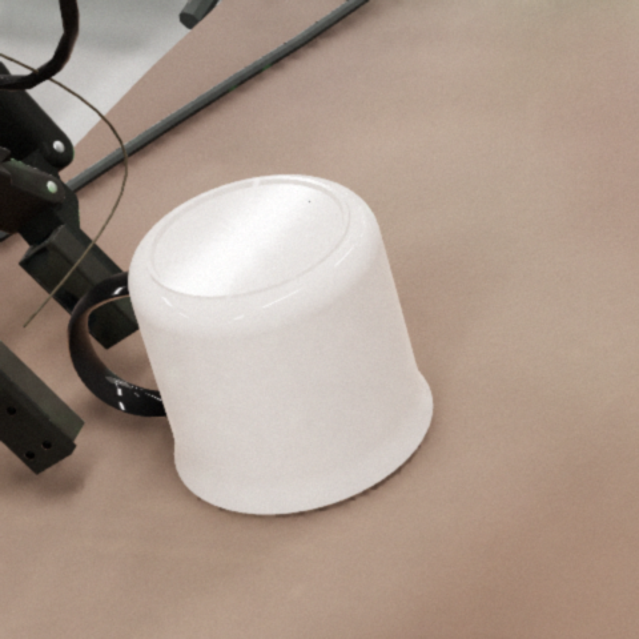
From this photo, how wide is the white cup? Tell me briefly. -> The width across the white cup works out to 11.6cm.
